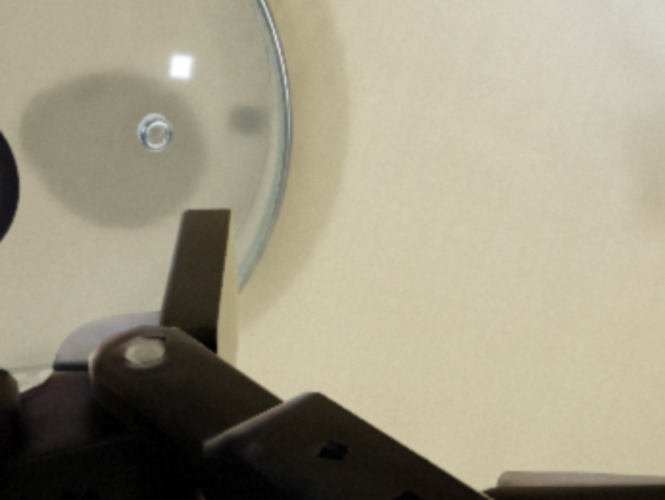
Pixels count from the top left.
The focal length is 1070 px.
<question>Tell me how far into the scene the spot at (383, 18) sits, measured from the camera.
a. 13.8 inches b. 7.4 inches</question>
<answer>a. 13.8 inches</answer>
<question>Checking: how far is the spot at (454, 131) from my camera right now?
a. 22.8 inches b. 14.5 inches</question>
<answer>b. 14.5 inches</answer>
<question>How far away does the spot at (512, 208) sit from the point where this was shot?
a. 15.1 inches b. 51.5 inches c. 8.2 inches d. 27.9 inches</question>
<answer>a. 15.1 inches</answer>
<question>distance from camera to the spot at (558, 381)?
a. 33.8 inches b. 16.3 inches</question>
<answer>b. 16.3 inches</answer>
<question>Checking: how far is the spot at (354, 33) from my camera right now?
a. 6.9 inches b. 13.8 inches</question>
<answer>b. 13.8 inches</answer>
<question>Find the distance between the spot at (629, 241) and the camera.
a. 28.2 inches b. 51.4 inches c. 15.5 inches</question>
<answer>c. 15.5 inches</answer>
